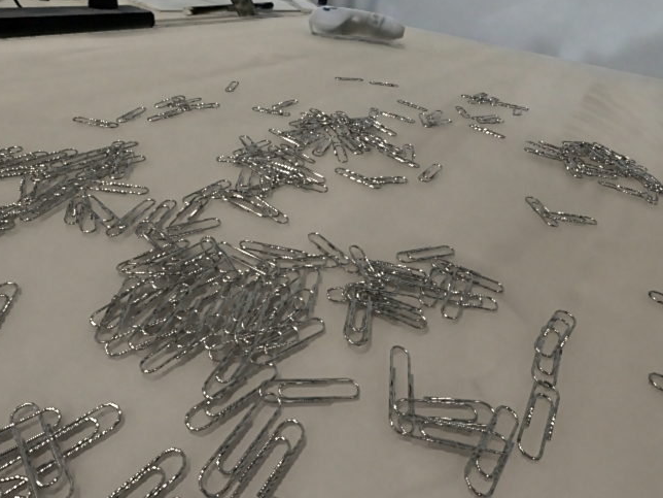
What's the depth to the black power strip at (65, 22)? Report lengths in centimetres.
Roughly 36.1 cm
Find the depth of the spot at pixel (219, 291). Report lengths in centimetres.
Roughly 13.2 cm
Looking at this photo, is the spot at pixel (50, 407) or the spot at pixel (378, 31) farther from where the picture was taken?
The spot at pixel (378, 31)
